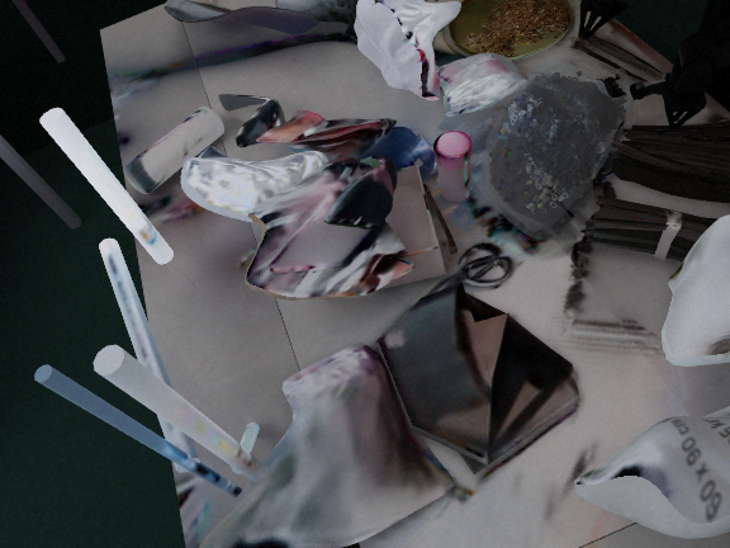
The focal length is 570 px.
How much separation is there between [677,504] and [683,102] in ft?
2.717

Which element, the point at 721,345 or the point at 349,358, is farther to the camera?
the point at 349,358

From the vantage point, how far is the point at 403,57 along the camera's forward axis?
1384mm

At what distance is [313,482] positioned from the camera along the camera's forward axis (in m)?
0.961

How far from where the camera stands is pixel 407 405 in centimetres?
106.3

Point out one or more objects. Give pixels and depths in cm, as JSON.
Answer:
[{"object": "white plastic bag", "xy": [487, 80], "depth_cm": 140.7}, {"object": "crumpled bag", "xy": [375, 480], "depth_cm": 98.6}]

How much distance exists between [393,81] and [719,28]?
697 millimetres

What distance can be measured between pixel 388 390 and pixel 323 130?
0.685 meters

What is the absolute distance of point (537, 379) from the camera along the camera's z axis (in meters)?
1.056

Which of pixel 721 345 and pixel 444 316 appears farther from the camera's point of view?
pixel 444 316

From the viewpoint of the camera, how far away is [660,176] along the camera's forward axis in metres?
1.212

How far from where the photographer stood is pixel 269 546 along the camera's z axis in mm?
902

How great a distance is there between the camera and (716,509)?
0.713m

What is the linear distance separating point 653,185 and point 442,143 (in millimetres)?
461

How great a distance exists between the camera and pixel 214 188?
3.992 ft

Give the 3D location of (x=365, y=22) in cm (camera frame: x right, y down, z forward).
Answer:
(0.0, -63.8, 144.5)

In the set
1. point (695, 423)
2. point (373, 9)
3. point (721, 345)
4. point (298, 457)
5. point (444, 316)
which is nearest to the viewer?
point (695, 423)

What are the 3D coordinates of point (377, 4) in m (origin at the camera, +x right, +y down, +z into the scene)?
(0.029, -0.664, 1.405)
